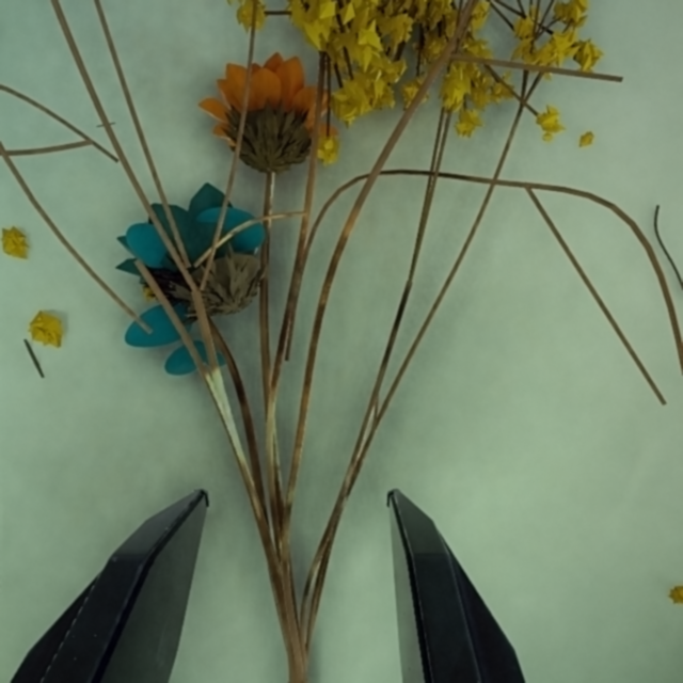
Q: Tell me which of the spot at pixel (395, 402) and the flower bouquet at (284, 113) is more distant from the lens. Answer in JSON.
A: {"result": "spot at pixel (395, 402)"}
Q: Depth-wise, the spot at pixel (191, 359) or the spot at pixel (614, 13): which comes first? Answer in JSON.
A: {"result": "spot at pixel (191, 359)"}
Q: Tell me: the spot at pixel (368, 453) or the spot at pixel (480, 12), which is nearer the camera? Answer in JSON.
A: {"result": "spot at pixel (480, 12)"}
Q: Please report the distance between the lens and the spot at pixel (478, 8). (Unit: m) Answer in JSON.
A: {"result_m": 0.089}
